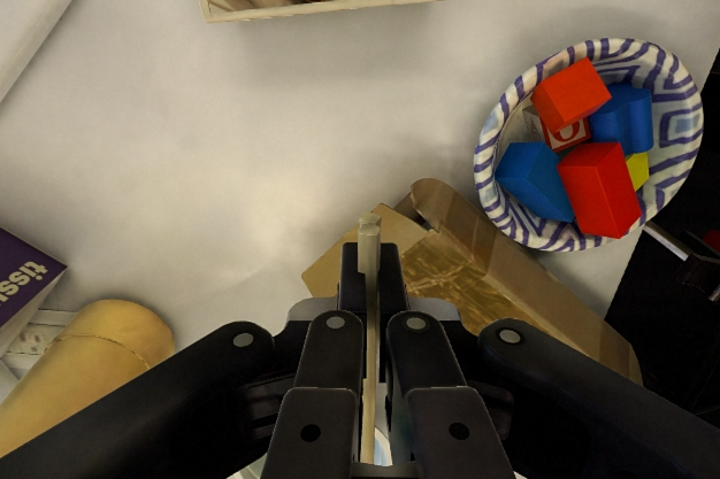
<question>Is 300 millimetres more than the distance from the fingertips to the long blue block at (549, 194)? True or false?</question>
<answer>True.</answer>
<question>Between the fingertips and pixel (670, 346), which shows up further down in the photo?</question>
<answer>Pixel (670, 346).</answer>
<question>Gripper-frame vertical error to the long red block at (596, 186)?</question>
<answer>Down: 18 millimetres.</answer>
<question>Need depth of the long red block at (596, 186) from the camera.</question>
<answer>268 millimetres.</answer>
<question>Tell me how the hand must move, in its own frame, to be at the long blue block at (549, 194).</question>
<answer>Right: 129 millimetres / down: 29 millimetres / forward: 152 millimetres.</answer>
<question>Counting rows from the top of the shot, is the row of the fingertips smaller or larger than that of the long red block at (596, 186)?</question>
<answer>Larger.</answer>
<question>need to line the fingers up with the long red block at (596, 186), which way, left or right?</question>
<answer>Right.</answer>
